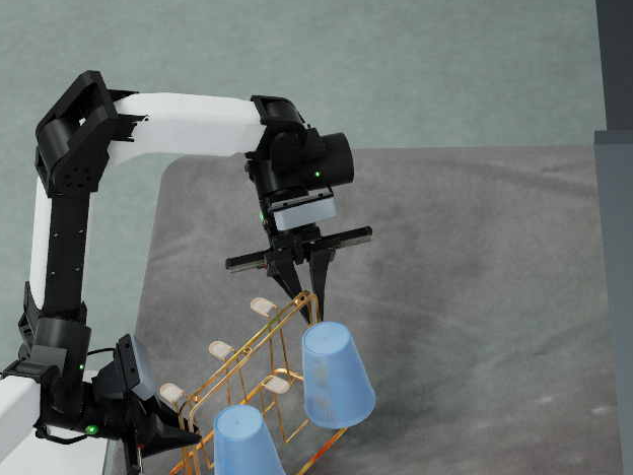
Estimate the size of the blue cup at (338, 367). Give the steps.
Actual span ≈ 12.6 cm
Opposite edges: (336, 321), (341, 428)
Span in the image = √((341 - 336)² + (428 - 321)²) = 107 px
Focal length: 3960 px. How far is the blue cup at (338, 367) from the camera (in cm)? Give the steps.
Distance = focal length × actual span / span in the image = 3960 × 12.6 / 107 = 466.3 cm
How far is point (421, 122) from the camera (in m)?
6.091
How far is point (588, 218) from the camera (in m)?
4.841
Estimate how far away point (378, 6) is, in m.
6.294
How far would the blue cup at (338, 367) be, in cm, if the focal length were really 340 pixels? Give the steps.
Distance = focal length × actual span / span in the image = 340 × 12.6 / 107 = 40.0 cm
